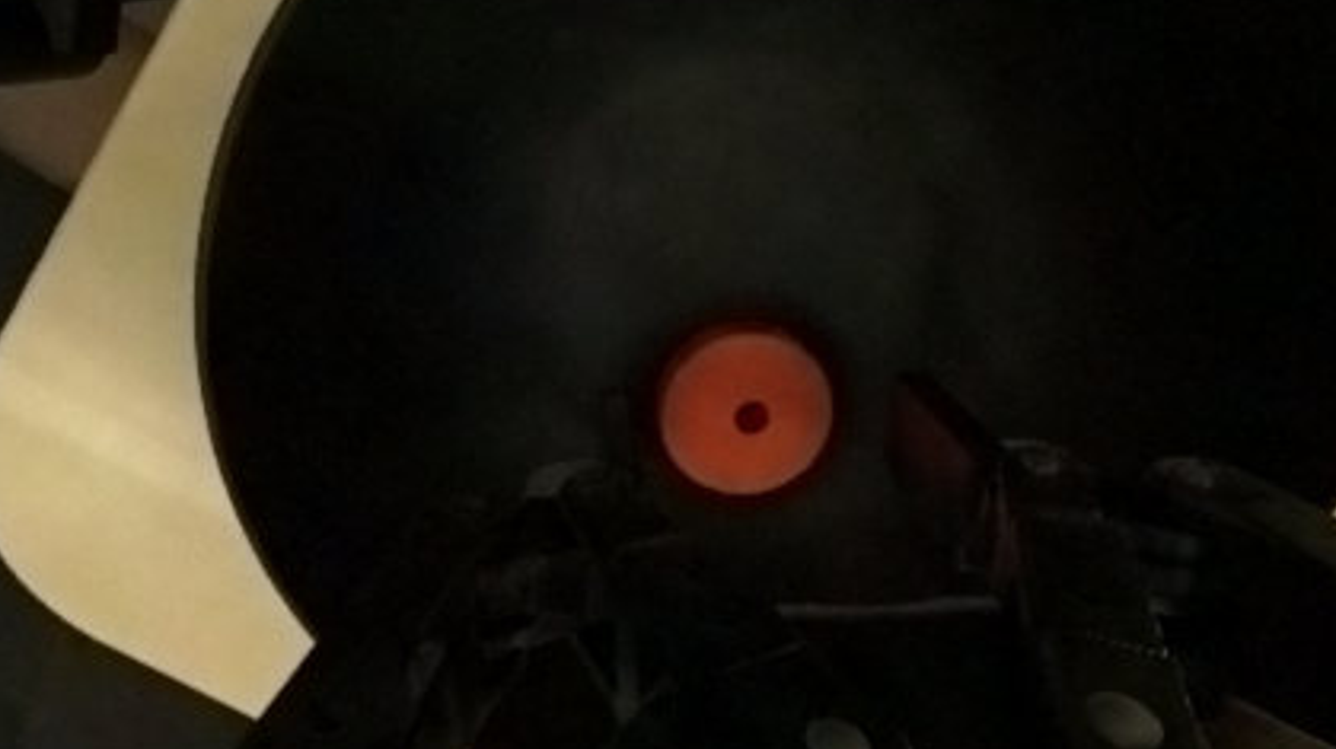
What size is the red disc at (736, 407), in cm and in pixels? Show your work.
True size ≈ 3.6 cm
Opposite edges: (657, 407), (831, 407)
Size in pixels = 831 − 657 = 174 px
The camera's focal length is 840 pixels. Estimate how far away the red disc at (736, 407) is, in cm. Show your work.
Distance = focal length × true size / size in pixels = 840 × 3.6 / 174 = 17.4 cm
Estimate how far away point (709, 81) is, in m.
0.163
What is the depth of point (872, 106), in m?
0.166
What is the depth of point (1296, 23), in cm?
11.2
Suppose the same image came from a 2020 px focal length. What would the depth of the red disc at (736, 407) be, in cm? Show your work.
Distance = focal length × true size / size in pixels = 2020 × 3.6 / 174 = 41.8 cm
